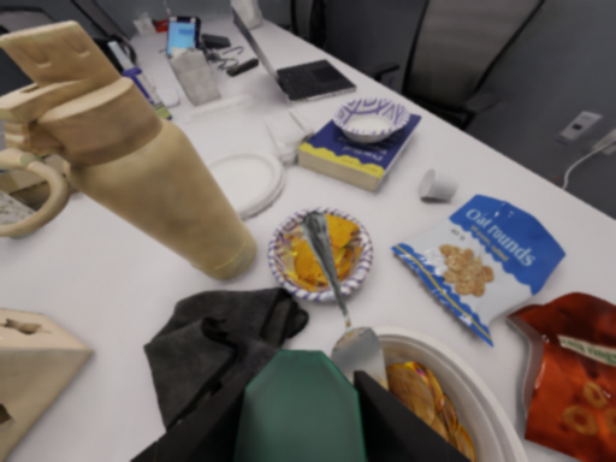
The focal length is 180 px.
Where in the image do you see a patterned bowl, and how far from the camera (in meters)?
(282, 274), 0.245 meters

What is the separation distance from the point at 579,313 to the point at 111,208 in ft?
1.473

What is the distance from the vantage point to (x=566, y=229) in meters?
0.283

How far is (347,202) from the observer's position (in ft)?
1.163

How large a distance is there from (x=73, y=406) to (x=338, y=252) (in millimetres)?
378

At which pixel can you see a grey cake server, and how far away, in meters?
(355, 343), 0.171 meters

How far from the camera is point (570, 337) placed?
18.3cm

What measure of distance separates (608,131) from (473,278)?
4.643ft

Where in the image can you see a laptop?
(303, 75)

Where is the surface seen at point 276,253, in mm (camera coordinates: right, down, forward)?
(-47, 33, 267)

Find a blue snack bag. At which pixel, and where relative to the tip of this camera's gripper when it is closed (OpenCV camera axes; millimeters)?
(498, 241), offset (267, -47, 180)

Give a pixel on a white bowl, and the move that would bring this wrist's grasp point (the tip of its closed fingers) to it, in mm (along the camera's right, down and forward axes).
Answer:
(489,415), offset (148, 86, 73)

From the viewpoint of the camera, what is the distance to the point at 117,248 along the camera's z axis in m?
0.345

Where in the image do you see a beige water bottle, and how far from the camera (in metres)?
(207, 232), 0.197 metres

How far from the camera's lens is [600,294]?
23.1 cm

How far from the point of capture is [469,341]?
21.7 centimetres

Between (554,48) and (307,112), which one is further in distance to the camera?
(554,48)

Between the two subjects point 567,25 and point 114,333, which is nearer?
point 114,333

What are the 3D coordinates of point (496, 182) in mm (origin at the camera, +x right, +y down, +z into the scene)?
(359, -93, 348)

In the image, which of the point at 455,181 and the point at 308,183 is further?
the point at 308,183

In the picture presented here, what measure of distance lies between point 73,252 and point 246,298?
1.277ft

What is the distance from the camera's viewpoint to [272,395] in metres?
0.059

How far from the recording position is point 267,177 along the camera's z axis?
16.38 inches
